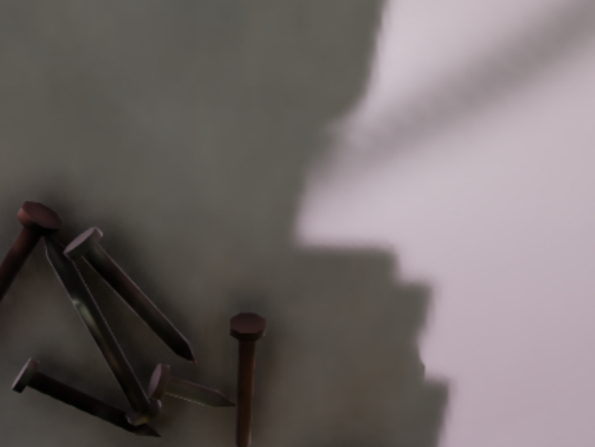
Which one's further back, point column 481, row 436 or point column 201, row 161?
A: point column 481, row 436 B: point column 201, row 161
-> A: point column 481, row 436
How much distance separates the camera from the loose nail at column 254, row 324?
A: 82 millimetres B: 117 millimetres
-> A: 82 millimetres
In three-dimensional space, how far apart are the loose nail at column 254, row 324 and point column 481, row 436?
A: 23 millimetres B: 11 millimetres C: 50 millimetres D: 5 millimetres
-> C: 50 millimetres
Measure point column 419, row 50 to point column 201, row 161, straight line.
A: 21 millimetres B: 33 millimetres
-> B: 33 millimetres
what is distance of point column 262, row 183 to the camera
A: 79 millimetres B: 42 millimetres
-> A: 79 millimetres
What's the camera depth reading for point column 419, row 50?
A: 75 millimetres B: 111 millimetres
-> A: 75 millimetres
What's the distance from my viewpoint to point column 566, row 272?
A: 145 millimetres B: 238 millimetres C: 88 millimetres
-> C: 88 millimetres
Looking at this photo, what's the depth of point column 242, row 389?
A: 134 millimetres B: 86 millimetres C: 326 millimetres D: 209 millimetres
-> B: 86 millimetres
